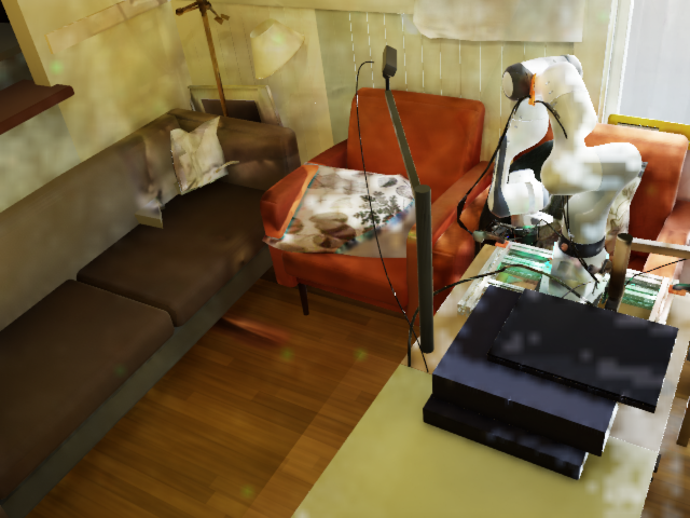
Distance (the dark case seen at <515, 407>, the black slab seen at <521, 446>): 0.08 meters.
camera depth of the closed black laptop seen at <644, 346>: 1.52 meters.
farther one between the surface at <305, 417> and the dark case seen at <515, 407>: The surface at <305, 417>.
the surface at <504, 466> range from camera: 1.48 meters.
further back: the black slab seen at <521, 446> or the surface at <392, 239>: The surface at <392, 239>.
range to the surface at <505, 117>: 2.77 meters.
the surface at <417, 489> or the surface at <542, 3> in front: The surface at <417, 489>.
